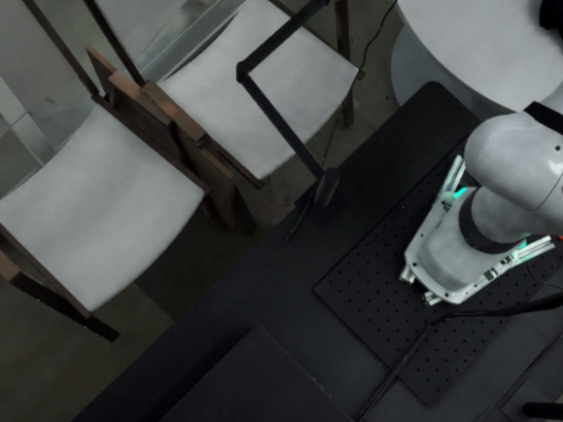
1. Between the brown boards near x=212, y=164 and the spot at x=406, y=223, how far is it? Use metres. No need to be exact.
About 0.5 m, straight-line.
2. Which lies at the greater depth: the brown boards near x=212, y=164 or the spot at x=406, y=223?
The brown boards near x=212, y=164 is farther.
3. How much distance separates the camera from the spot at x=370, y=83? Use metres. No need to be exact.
About 2.4 m from the camera.
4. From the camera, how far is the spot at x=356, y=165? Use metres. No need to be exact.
Somewhere near 1.5 m.
